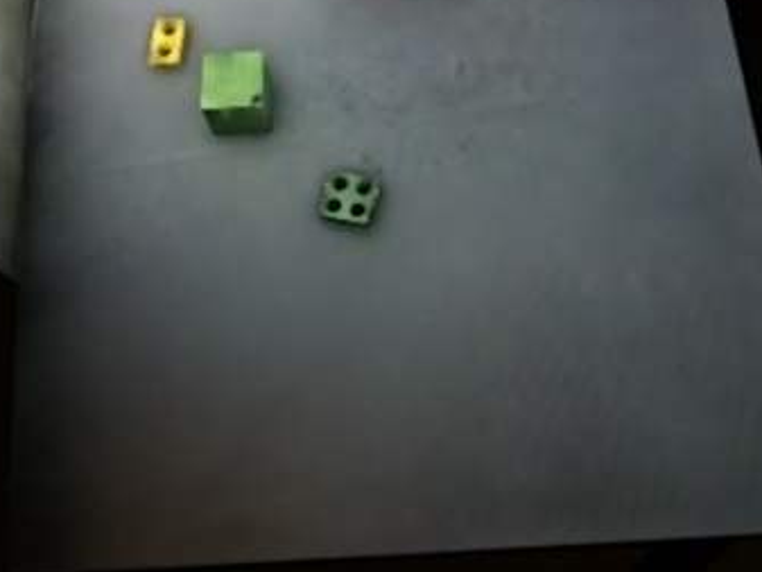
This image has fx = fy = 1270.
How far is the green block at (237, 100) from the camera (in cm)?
107.1
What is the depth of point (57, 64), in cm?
112.7
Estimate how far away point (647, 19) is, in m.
1.039
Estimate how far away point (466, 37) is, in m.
1.063
